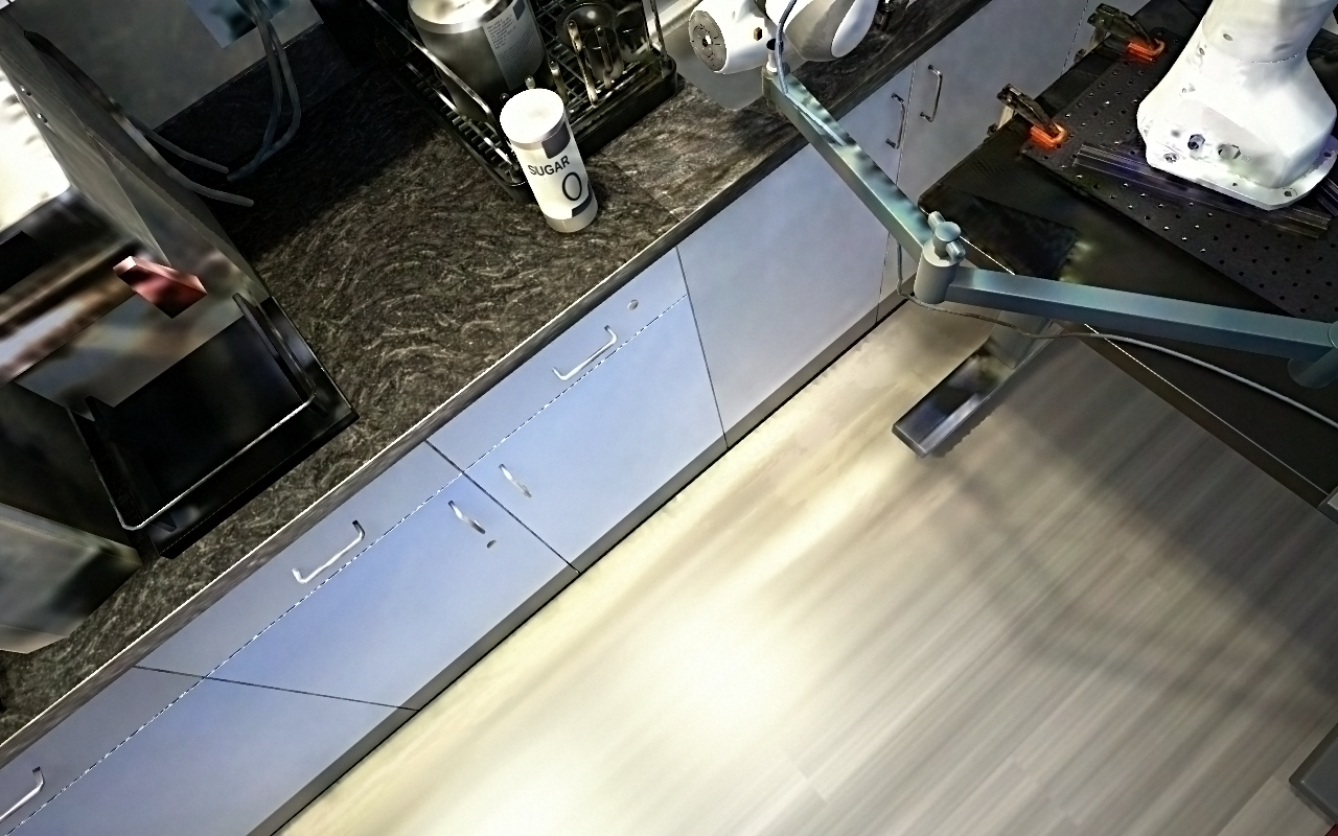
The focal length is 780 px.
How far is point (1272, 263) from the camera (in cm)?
94.5
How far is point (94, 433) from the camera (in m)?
1.053
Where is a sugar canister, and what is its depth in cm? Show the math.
Location: (572, 207)
Edge pixels: (532, 188), (585, 168)
Size in the image = sqrt((585 - 532)^2 + (188 - 168)^2) = 57 px
Real size: about 7.3 cm
Distance = focal length * real size / size in the image = 780 * 7.3 / 57 = 99.9 cm
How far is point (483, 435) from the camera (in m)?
1.104
